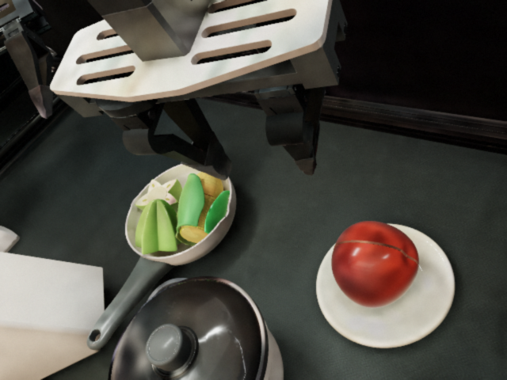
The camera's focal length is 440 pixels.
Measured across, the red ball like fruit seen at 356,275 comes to five centimetres.
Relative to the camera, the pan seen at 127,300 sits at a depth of thirty-eight centimetres.
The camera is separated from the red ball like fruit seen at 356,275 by twenty-nine centimetres.
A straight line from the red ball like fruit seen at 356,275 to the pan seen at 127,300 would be twenty centimetres long.
